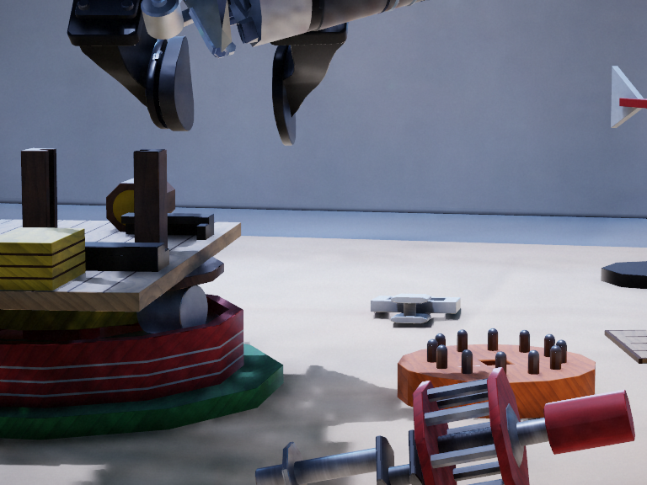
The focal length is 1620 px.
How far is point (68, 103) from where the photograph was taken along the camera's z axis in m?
1.39

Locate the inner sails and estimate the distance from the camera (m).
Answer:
(634, 338), 0.743 m

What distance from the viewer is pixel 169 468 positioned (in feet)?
1.73

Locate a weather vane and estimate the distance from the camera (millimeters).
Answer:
[628,106], 961 millimeters

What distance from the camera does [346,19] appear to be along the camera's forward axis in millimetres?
345

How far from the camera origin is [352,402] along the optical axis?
624 millimetres

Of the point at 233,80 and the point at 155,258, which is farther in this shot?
the point at 233,80

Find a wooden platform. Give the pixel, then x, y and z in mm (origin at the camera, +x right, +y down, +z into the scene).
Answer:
[103,251], at (-79, 3, 584)

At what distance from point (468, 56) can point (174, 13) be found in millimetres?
736

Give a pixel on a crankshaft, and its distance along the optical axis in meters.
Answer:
(457, 447), 0.471 meters

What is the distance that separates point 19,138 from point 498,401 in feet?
3.30

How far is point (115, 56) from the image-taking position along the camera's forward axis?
632mm

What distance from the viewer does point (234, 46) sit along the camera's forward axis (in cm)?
34.2

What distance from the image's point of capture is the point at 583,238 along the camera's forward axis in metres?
1.15

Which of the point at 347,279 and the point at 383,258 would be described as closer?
the point at 347,279

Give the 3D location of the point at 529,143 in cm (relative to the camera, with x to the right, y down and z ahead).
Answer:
(16.5, -7.9, 129.4)

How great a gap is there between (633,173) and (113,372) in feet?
2.52

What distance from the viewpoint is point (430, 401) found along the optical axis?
474mm

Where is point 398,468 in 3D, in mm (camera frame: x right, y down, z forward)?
(22, 66, 473)

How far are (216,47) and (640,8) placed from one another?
3.152ft

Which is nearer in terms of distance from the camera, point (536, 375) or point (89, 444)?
point (89, 444)
